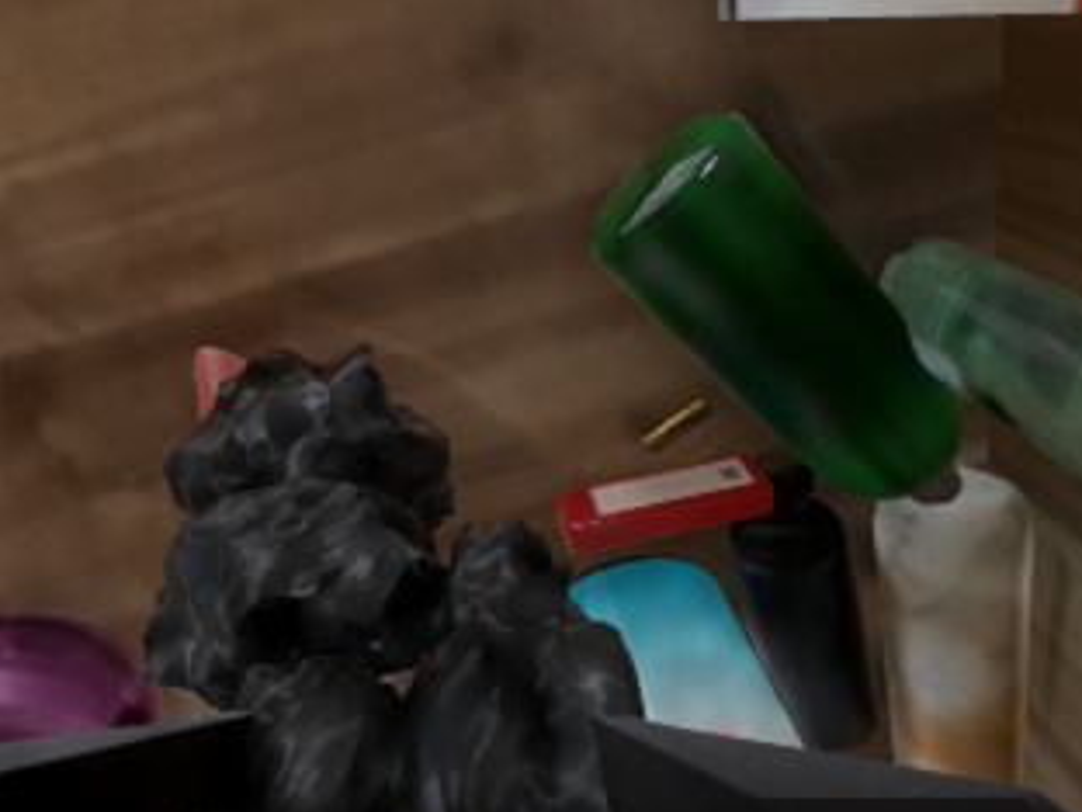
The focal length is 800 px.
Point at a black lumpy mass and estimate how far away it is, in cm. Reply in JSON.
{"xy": [296, 525], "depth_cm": 12.5}
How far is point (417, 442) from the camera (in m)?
0.16
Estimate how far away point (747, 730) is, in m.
0.20
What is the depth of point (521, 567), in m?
0.12
